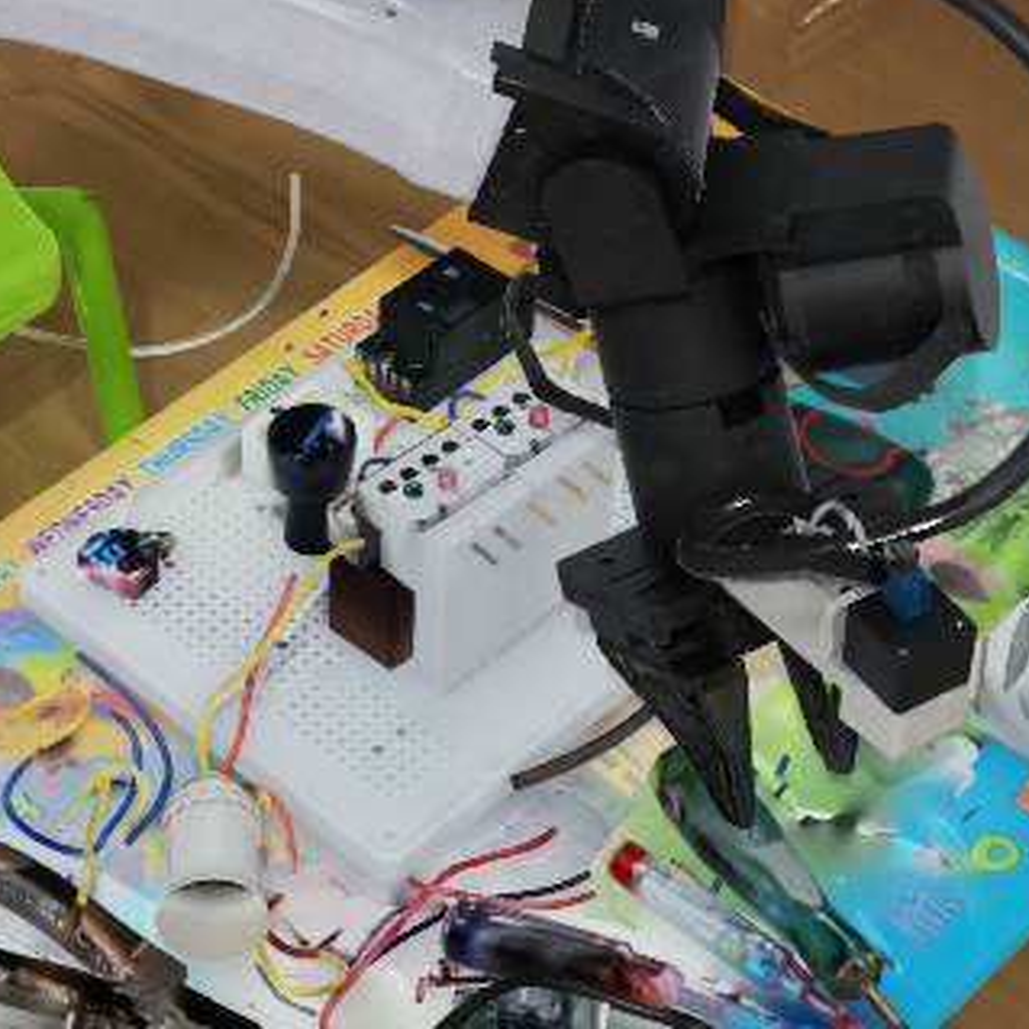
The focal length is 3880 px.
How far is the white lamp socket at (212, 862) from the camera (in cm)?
136.1
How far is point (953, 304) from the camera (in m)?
1.184
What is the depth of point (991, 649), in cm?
135.6
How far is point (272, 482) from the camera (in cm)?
141.1
